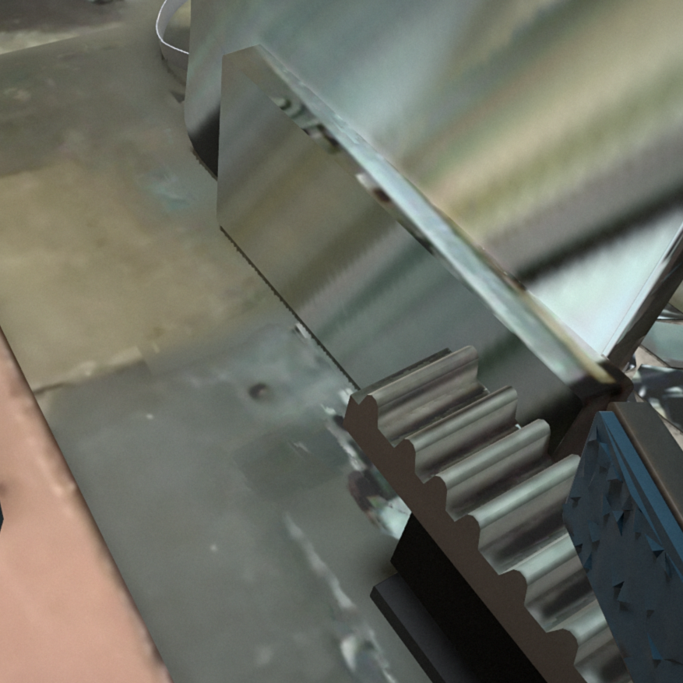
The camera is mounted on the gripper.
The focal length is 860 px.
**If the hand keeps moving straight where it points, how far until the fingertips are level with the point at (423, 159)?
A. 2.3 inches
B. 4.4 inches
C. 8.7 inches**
C

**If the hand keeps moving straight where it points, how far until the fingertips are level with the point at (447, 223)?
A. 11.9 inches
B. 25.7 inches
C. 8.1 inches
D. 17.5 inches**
C

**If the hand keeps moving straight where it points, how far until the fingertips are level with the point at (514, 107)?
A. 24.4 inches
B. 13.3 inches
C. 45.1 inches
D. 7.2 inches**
D

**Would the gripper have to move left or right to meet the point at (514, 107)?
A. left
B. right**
B

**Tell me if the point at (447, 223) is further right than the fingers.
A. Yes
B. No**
A

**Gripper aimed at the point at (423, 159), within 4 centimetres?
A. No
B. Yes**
A

